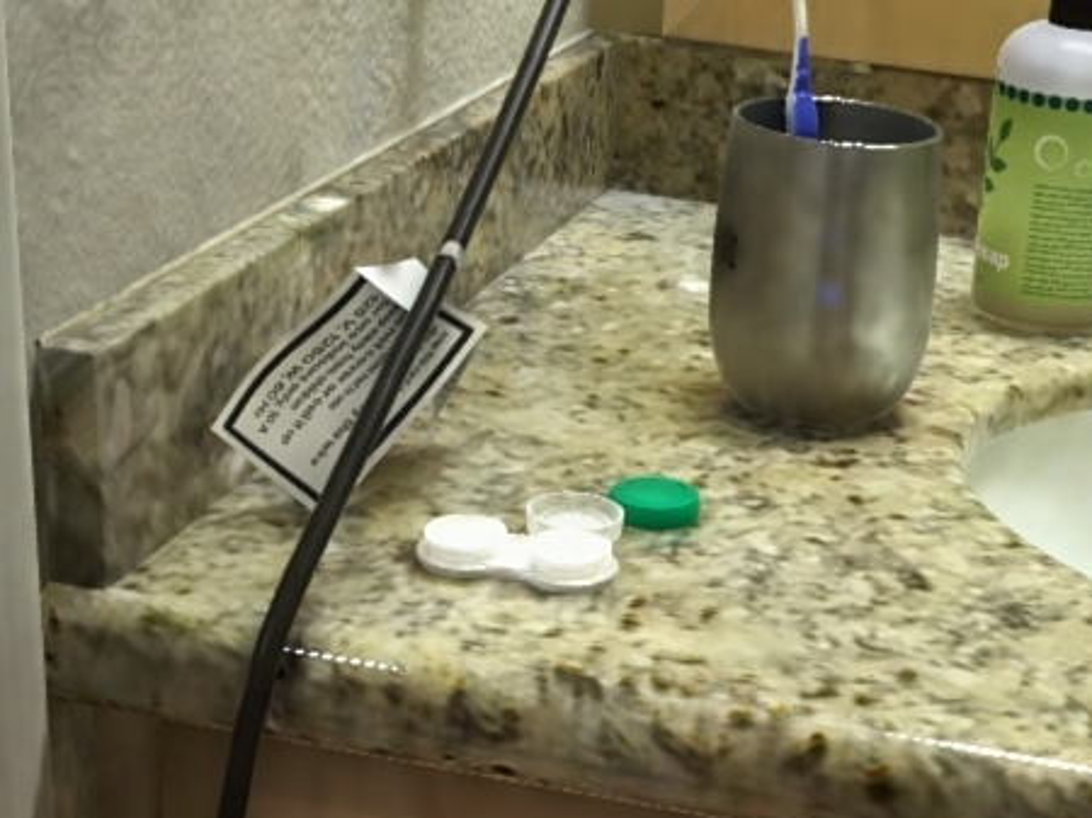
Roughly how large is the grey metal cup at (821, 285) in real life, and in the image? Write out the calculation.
True size: about 13.2 cm
Endpoints: (810, 424), (838, 97)
Size in pixels = sqrt((838 - 810)^2 + (424 - 97)^2) = 328 px
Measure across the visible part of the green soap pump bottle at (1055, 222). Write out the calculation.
True size: about 12.8 cm
Endpoints: (1042, 332), (1078, 31)
Size in pixels = sqrt((1078 - 1042)^2 + (332 - 31)^2) = 303 px
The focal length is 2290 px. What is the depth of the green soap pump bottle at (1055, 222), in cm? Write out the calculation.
Depth = focal length * true size / size in pixels = 2290 * 12.8 / 303 = 96.7 cm
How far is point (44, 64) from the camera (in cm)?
63.9
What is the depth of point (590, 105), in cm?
111.2
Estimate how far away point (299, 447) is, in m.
0.741
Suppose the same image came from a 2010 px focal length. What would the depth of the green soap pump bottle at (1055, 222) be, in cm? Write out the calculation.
Depth = focal length * true size / size in pixels = 2010 * 12.8 / 303 = 84.9 cm
